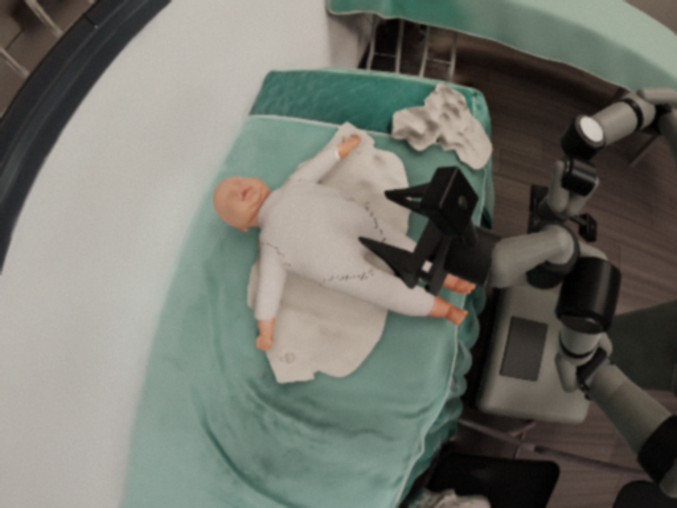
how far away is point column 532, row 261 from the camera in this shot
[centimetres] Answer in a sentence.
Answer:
The depth is 23.6 centimetres.
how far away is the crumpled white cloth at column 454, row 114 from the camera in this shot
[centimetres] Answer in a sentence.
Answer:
The depth is 59.1 centimetres.
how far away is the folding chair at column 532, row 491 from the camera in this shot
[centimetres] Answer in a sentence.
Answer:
The depth is 52.8 centimetres.
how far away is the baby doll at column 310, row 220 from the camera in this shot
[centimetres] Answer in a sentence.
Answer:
The depth is 47.9 centimetres.
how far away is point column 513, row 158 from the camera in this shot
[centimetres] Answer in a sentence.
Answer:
The depth is 126.4 centimetres.
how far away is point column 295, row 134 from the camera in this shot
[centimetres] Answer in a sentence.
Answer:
The depth is 66.6 centimetres.
